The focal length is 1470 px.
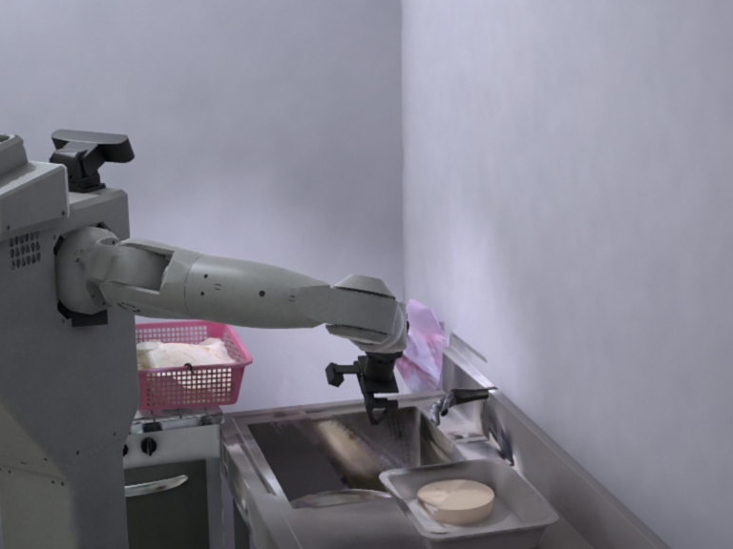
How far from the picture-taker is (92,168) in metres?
2.730

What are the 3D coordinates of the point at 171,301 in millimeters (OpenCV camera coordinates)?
(-330, 46, 2503)

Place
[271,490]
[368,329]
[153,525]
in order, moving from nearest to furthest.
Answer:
1. [368,329]
2. [271,490]
3. [153,525]

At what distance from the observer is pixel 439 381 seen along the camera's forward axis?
362.6 cm

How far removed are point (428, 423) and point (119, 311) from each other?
37.71 inches

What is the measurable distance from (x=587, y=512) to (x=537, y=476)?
10.01 inches

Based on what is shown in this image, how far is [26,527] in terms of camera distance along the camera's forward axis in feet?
9.114

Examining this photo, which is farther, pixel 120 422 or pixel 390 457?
pixel 390 457

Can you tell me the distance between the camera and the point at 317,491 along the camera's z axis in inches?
137.76

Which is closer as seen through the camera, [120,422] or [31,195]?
[31,195]

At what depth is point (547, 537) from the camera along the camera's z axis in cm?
279.5

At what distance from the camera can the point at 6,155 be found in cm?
249.5

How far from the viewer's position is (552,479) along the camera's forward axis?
9.602 feet

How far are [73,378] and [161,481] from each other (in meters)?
0.648

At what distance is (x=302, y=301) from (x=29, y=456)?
0.641 meters

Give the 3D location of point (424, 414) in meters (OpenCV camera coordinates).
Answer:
(0.136, 0.330, 3.476)

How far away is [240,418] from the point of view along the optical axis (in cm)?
344.8
